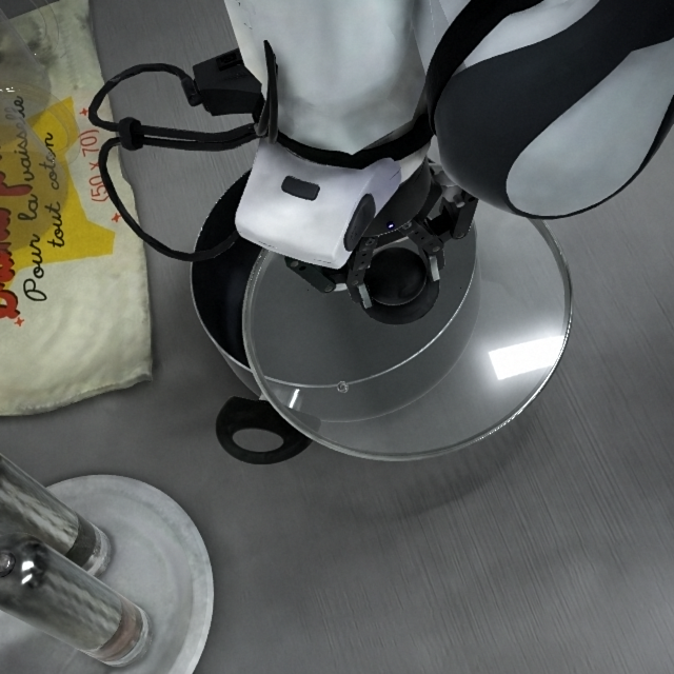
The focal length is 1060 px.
what is distance of point (325, 23) to the camera
1. 5.7 in
2. 32.3 in
3. 10.2 in
4. 18.2 in
4. 18.2 in
As seen in the photo, which lies farther from the camera: point (277, 595) or point (498, 70)?
1. point (498, 70)
2. point (277, 595)
2. point (277, 595)
Nearer to camera: point (172, 478), or point (304, 219)?
1. point (172, 478)
2. point (304, 219)
2. point (304, 219)
